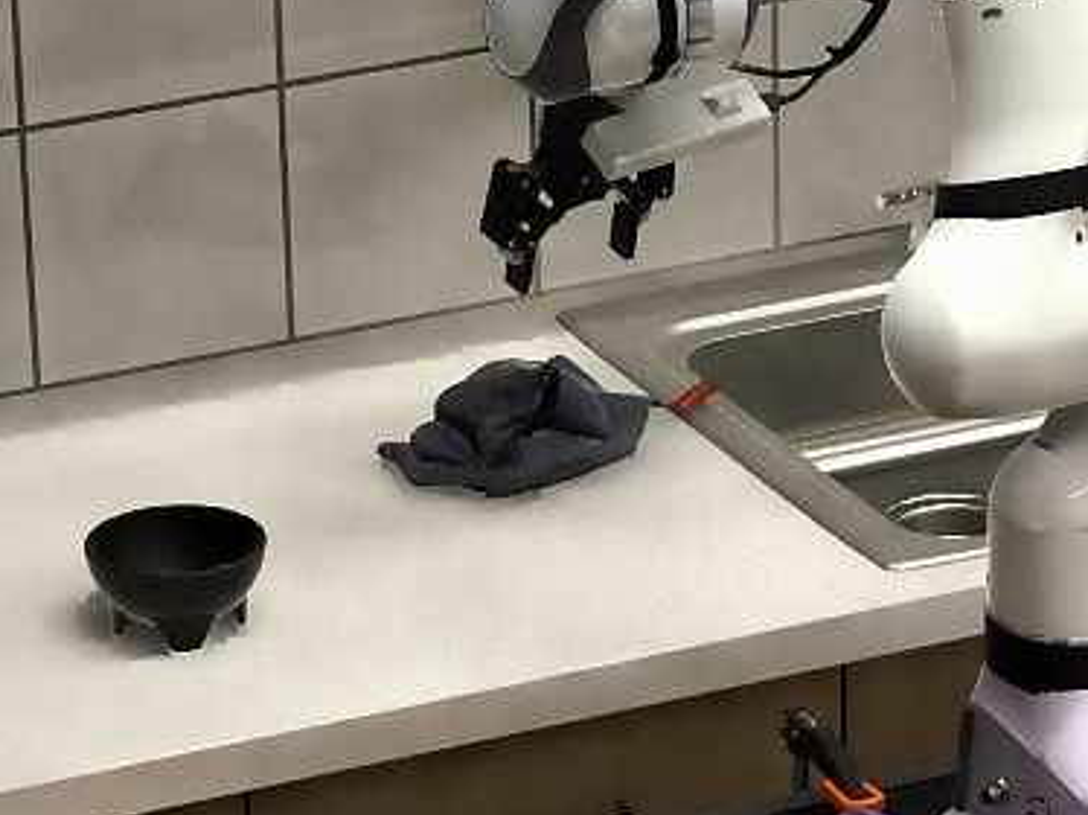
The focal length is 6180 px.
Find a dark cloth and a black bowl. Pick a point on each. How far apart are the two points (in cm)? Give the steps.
Dark cloth: at (557, 432), depth ≈ 433.0 cm
Black bowl: at (190, 580), depth ≈ 405.9 cm
Difference across the image ≈ 27.0 cm
Depth difference = 433.0 − 405.9 = 27.1 cm
Distance = √(difference across the image² + depth difference²) = √(27.0² + 27.1²) = 38.3 cm
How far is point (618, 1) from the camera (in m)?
3.998
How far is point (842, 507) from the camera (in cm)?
426.9
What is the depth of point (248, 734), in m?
3.976
